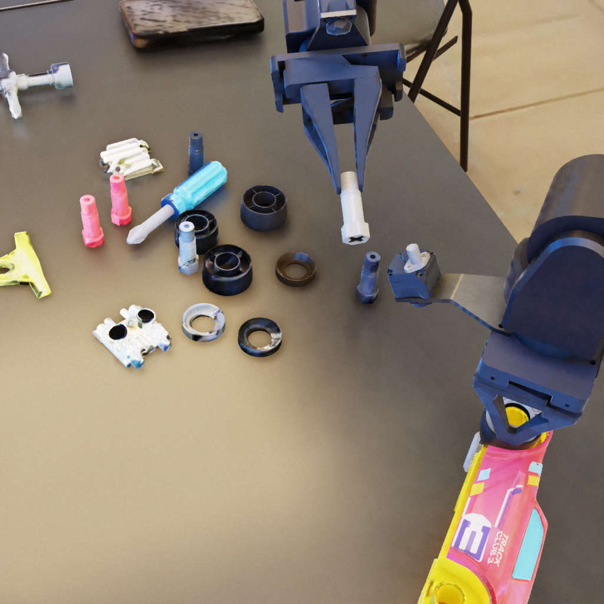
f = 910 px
The straight-line distance between the spot at (149, 41) and the blue screwdriver at pixel (202, 189) is 10.9 inches.
In the real scene, the white bolt at pixel (348, 182) and the black ring at pixel (245, 330) are separated by 7.5 inches, point to point.
Of the black ring at pixel (245, 330) and the white bolt at pixel (348, 182), the one sitting further away is the black ring.
The direct distance between the red bolt at pixel (88, 236) and the spot at (423, 286) works out to 16.0 inches.
The blue screwdriver at pixel (202, 189) lies at roughly 35.5 inches from the camera.
Along the camera's viewing axis, the spot at (149, 41) is 42.4 inches out.
